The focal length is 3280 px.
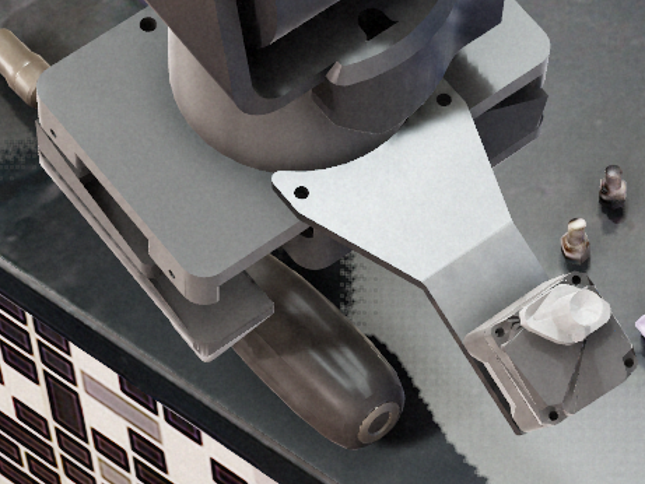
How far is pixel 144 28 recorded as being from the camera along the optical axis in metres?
0.75

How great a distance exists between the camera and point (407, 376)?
845 millimetres

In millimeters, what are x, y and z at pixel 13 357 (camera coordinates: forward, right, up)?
(1081, -102, -38)

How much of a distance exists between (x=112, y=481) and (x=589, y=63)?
27.8 centimetres

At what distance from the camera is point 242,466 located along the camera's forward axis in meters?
1.02

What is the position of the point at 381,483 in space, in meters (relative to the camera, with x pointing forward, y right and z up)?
(0.827, 0.015, -0.061)

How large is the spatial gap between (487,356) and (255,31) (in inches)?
3.60

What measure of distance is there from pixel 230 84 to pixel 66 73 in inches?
3.17

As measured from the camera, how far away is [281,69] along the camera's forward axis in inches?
26.75

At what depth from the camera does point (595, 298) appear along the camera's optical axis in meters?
0.68

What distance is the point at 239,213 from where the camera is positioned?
720 millimetres

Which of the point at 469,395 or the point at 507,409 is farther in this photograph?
the point at 469,395

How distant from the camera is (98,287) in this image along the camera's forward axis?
0.86 m

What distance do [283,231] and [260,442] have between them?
132mm

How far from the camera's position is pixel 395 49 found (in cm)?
68.3

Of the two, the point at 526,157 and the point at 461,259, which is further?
the point at 526,157

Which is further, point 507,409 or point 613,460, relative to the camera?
point 613,460
